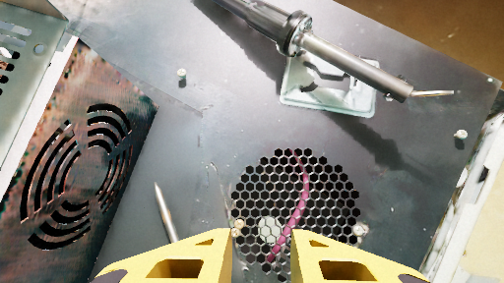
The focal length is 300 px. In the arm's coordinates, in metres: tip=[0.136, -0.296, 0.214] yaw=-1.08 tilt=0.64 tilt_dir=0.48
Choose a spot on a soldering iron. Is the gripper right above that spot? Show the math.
Soldering iron: at (298, 25)
Going straight down, the gripper lands at: (259, 213)
Offset right in the picture ~ 0.019 m
Offset up in the picture ~ 0.107 m
Picture right, in the arm's axes = (cos(yaw), sin(yaw)) = (cos(-1.08), sin(-1.08)) = (0.471, -0.882)
Picture up, in the arm's axes = (-sin(yaw), cos(yaw)) = (0.882, 0.471)
Move = offset right * picture right + offset up * picture up = 0.019 * (0.471, -0.882) + 0.107 * (0.882, 0.471) = (0.103, 0.034) m
Target = tip + move = (0.136, -0.296) + (0.103, 0.034) = (0.239, -0.262) m
Length of the move = sqrt(0.103**2 + 0.034**2) = 0.108 m
Lined up (within 0.02 m)? 0.108 >= 0.02, so no
